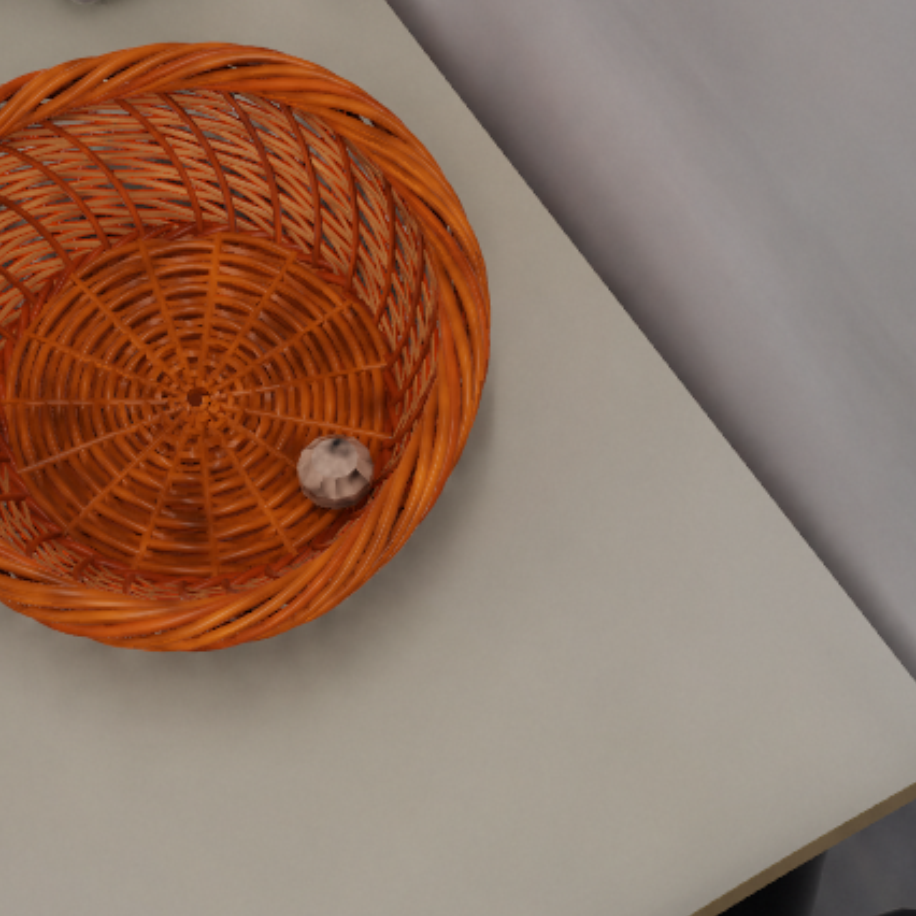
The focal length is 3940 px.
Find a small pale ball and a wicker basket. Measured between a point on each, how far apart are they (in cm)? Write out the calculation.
Small pale ball: pixel (336, 484), depth ≈ 166.0 cm
Wicker basket: pixel (231, 332), depth ≈ 172.6 cm
Offset across the image ≈ 8.1 cm
Depth offset = 172.6 − 166.0 = 6.6 cm
Total distance = √(offset across the image² + depth offset²) = √(8.1² + 6.6²) = 10.4 cm
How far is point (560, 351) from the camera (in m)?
1.73
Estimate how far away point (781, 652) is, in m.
1.66
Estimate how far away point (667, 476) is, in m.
1.70
